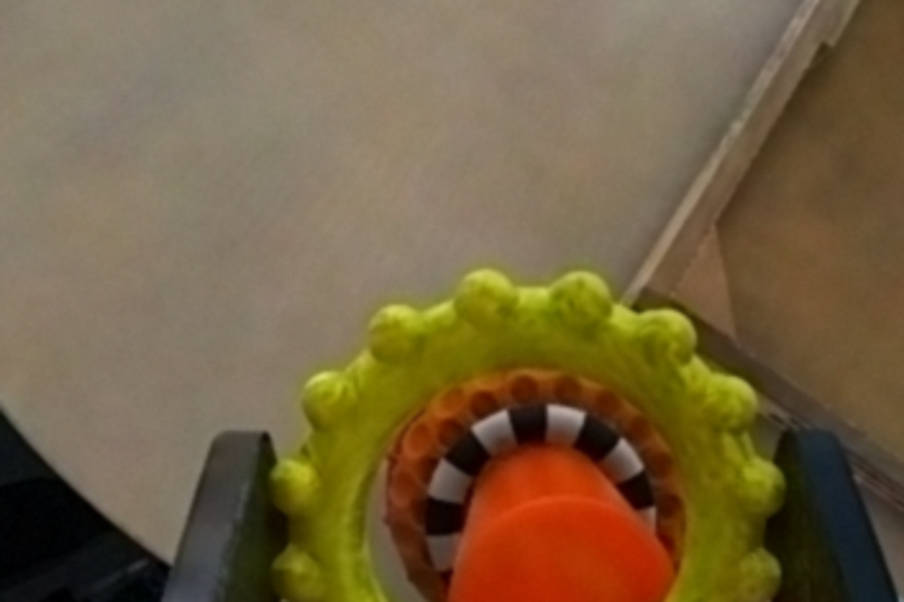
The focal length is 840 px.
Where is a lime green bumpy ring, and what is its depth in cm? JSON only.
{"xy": [359, 403], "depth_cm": 10.1}
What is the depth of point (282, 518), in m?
0.11
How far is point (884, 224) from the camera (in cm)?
32.4
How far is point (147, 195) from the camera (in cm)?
33.0
